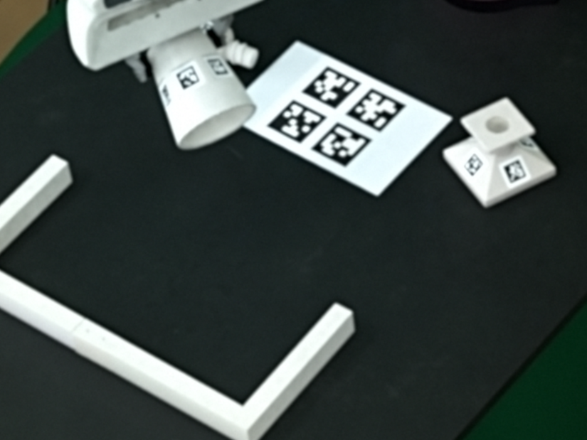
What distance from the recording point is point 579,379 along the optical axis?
319.0 centimetres

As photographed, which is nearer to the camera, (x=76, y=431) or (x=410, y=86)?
(x=76, y=431)

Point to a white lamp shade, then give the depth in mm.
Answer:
(223, 109), 2326 mm

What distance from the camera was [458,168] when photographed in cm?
247.3

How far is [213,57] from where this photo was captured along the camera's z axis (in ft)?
7.746

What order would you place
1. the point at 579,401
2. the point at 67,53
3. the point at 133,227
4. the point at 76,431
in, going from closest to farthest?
the point at 76,431 → the point at 133,227 → the point at 67,53 → the point at 579,401

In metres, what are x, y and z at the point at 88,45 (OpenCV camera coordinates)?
(-0.196, -0.168, 2.296)

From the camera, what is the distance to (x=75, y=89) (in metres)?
2.613

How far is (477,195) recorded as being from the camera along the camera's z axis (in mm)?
2455

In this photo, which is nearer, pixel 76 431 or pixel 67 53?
pixel 76 431

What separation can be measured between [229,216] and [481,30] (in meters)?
0.368

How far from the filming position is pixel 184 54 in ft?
7.706

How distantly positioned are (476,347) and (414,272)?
0.114 m

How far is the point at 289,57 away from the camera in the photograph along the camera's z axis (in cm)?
261.5

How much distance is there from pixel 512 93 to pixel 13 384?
0.620 m

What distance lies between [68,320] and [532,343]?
45.5 cm

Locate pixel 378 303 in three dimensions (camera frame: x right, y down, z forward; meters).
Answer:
(0.084, 0.083, 2.377)

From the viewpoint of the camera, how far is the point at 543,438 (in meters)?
3.139
